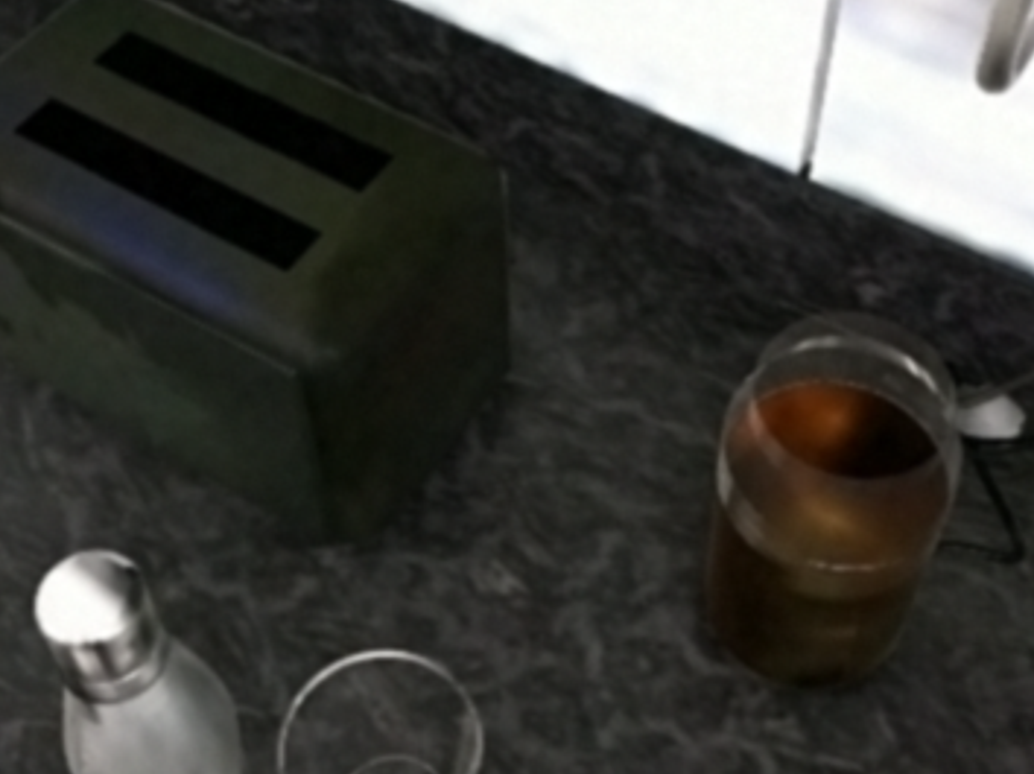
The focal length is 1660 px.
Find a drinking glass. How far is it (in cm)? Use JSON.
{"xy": [384, 749], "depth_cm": 80.5}
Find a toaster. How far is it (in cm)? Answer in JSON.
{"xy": [340, 302], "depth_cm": 75.6}
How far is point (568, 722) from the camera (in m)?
0.822
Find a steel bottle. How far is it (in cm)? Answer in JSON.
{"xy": [144, 763], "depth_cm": 62.2}
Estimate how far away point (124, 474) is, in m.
0.909
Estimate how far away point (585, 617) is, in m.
0.858
